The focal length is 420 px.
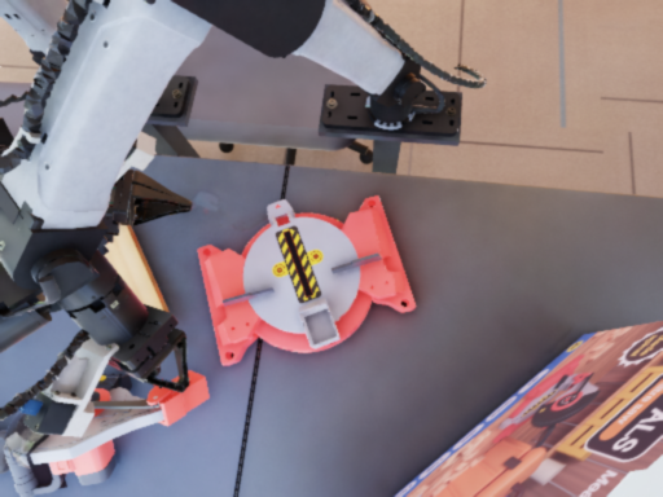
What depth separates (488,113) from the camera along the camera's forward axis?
1425 mm

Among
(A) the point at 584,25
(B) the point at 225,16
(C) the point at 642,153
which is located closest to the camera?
(B) the point at 225,16

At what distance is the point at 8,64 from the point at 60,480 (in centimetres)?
174.8

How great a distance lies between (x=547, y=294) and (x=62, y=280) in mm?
544

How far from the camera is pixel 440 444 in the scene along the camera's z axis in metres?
0.519

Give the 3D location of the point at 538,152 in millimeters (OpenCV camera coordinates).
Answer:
(670, -313, 1375)

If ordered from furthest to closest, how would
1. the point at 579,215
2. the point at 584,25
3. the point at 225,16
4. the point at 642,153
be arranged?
the point at 584,25 → the point at 642,153 → the point at 579,215 → the point at 225,16

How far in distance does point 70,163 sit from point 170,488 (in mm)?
432

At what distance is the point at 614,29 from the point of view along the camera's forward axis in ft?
4.853

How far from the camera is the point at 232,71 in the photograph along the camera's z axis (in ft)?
3.317

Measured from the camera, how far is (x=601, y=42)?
1.469 metres

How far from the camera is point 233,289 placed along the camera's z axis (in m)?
0.543

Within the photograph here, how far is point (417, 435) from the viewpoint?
1.717 feet

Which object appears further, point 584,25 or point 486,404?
point 584,25

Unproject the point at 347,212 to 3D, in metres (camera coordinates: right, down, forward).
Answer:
(0.023, -0.051, 0.608)

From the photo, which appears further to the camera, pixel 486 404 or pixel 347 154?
pixel 347 154

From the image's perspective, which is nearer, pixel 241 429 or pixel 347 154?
pixel 241 429

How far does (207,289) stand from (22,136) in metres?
0.325

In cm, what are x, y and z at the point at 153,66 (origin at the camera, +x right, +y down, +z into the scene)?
(-11.2, -11.4, 26.6)

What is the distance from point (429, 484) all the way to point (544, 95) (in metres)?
1.383

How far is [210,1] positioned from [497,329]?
1.603ft

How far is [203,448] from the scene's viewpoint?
535 mm

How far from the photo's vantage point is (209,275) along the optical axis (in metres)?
0.567
